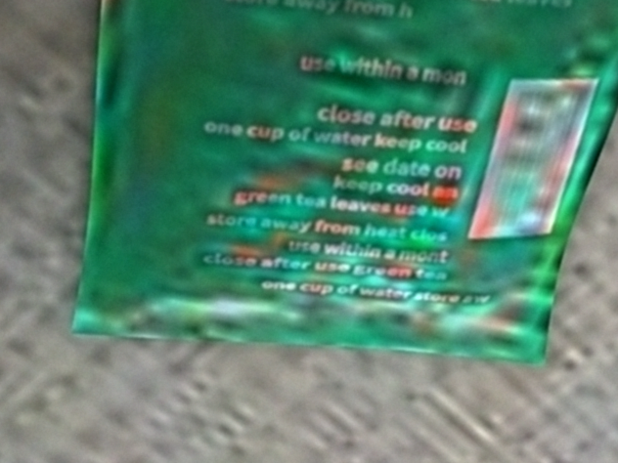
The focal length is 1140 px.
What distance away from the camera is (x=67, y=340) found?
0.205 meters

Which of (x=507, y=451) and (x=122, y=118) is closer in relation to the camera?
(x=122, y=118)

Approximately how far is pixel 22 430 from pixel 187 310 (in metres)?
0.043

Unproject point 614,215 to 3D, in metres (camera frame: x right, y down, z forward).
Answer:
(0.053, -0.003, 0.197)

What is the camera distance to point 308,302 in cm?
19.8

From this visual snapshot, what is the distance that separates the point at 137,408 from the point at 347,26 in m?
0.086

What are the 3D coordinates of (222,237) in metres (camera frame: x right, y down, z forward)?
(-0.014, 0.001, 0.186)

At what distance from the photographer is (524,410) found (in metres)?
0.218

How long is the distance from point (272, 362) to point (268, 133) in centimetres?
5.1

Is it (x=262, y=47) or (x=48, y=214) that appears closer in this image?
(x=262, y=47)

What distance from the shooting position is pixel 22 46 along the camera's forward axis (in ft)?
0.584

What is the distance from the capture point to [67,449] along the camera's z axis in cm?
21.7

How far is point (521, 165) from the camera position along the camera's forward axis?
182 mm

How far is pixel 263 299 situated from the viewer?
197 millimetres

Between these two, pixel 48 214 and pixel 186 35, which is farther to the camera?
pixel 48 214

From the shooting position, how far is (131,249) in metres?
0.190

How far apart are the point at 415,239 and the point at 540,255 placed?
2.3cm

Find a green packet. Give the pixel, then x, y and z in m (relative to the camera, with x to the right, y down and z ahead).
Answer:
(375,13), at (0.010, -0.032, 0.168)
